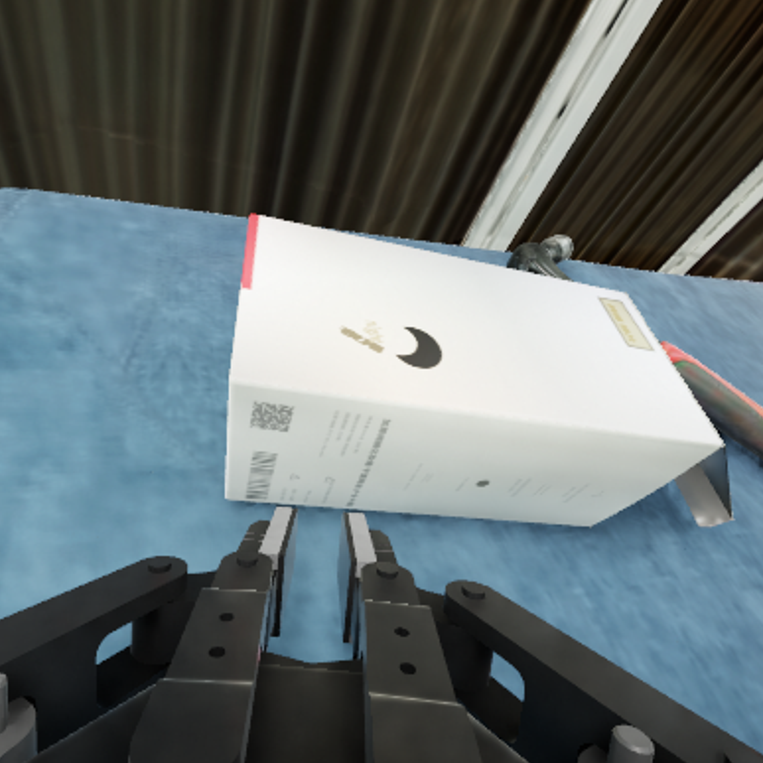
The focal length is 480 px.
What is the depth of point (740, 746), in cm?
6.7
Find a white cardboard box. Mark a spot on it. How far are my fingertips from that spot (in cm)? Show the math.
Where the fingertips would meet: pixel (317, 549), depth ~ 14.8 cm
White cardboard box: pixel (399, 330), depth ~ 19.0 cm
Ahead = object depth - fingertip depth = 19.0 - 14.8 = 4.2 cm
Right of the fingertips ~ 3.2 cm
Down from the fingertips ~ -7.5 cm
Total distance = sqrt(ahead**2 + right**2 + down**2) = sqrt(4.2**2 + 3.2**2 + (-7.5)**2) = 9.2 cm
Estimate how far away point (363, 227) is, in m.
0.502
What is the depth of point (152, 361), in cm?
25.4
